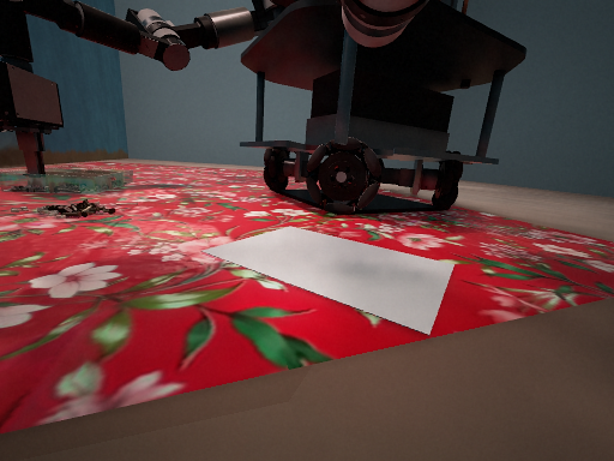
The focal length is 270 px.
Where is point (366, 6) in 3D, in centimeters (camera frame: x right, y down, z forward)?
(5.0, -18.8, 23.0)

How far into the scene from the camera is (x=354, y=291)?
8.16 inches

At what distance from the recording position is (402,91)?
2.005ft

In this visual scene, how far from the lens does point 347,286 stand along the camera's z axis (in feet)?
0.703

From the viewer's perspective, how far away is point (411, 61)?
1.806ft

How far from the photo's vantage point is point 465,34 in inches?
16.61

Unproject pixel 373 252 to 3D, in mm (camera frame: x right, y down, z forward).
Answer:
(73, 24, 300)

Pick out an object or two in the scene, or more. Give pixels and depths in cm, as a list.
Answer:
- white paper sheet [337, 261]: 26.7 cm
- clear compartment box [92, 183]: 51.1 cm

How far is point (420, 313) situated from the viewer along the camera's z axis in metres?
0.182

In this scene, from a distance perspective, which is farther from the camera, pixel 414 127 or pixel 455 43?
pixel 414 127

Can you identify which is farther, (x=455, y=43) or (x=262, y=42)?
(x=262, y=42)

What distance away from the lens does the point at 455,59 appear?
20.55 inches

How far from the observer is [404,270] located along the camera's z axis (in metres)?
0.255

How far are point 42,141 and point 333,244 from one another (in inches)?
22.94

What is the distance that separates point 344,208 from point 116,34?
61.8cm

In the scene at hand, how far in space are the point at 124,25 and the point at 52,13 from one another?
122 mm

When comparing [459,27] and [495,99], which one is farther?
[495,99]

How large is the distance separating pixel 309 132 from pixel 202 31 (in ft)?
1.543
